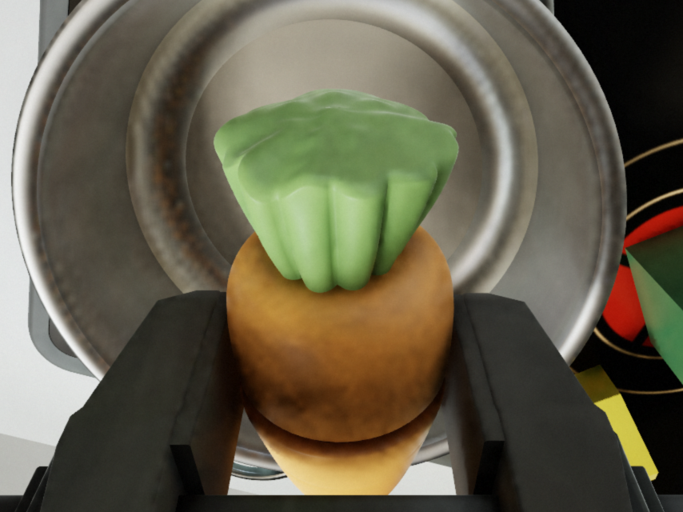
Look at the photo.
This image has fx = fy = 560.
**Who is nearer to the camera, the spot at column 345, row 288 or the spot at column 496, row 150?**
spot at column 345, row 288

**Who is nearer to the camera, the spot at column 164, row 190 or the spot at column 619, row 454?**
spot at column 619, row 454

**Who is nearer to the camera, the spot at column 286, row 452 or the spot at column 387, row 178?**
spot at column 387, row 178

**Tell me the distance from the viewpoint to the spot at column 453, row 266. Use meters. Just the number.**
0.171

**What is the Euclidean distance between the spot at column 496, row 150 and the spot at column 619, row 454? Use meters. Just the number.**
0.104

